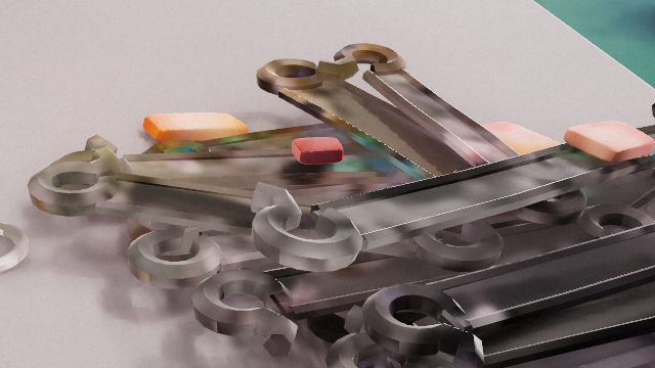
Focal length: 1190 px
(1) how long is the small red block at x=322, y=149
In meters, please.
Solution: 0.013 metres
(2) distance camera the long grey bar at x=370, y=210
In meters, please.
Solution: 0.231 metres
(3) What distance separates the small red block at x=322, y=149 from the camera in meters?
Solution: 0.293 metres
